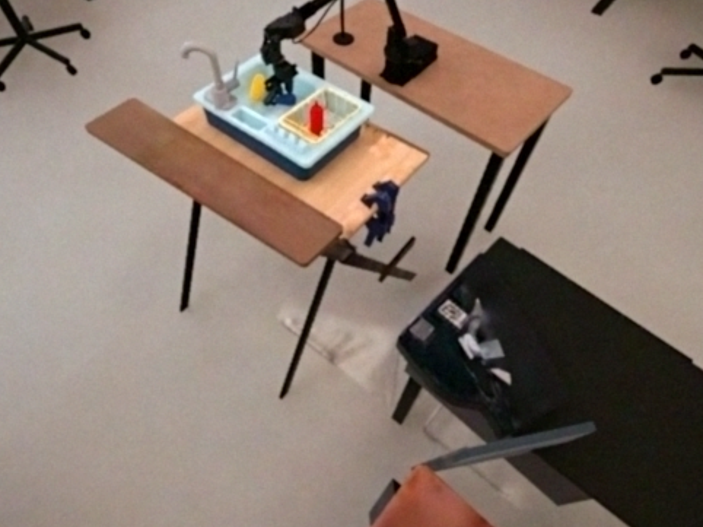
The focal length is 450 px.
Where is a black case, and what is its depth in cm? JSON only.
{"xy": [515, 374], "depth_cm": 87.3}
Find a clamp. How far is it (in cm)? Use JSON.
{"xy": [379, 224], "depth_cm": 108.8}
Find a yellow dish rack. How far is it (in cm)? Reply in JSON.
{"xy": [304, 130], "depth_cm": 106.5}
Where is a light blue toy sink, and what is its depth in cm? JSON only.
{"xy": [250, 121], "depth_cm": 112.5}
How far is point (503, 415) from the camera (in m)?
0.829
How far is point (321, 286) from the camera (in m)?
1.202
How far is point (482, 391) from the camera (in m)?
0.854
